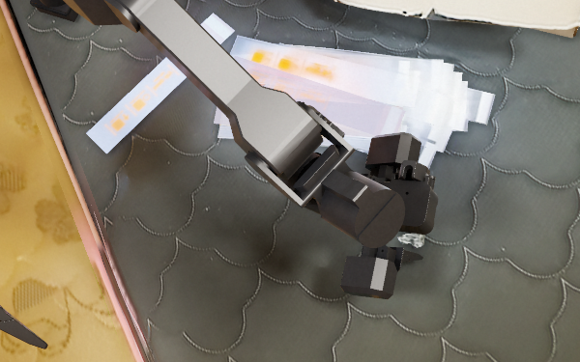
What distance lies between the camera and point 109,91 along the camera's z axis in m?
0.917

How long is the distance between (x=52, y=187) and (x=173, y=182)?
169 millimetres

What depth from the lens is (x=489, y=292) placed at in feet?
2.522

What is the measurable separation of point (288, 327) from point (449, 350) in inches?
7.47

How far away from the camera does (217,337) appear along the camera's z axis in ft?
2.591

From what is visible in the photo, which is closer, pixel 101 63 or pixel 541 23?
pixel 541 23

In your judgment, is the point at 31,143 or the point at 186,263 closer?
the point at 186,263

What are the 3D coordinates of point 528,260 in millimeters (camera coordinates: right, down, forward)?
(285, 95, 777)

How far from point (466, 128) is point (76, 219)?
0.524 m

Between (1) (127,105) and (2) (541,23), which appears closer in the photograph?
(2) (541,23)

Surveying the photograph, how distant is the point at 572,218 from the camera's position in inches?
30.99

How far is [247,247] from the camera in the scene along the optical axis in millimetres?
823

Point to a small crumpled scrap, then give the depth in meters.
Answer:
(417, 241), 0.791 meters

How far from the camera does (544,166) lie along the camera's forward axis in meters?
0.812

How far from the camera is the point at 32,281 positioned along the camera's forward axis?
83.8 cm

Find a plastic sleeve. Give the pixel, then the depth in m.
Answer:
(314,69), 0.877 m

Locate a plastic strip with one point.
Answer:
(123, 122)

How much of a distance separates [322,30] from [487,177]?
0.990 feet

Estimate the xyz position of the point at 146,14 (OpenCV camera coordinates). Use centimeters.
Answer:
(-12.8, -14.8, 58.1)

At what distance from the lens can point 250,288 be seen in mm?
804
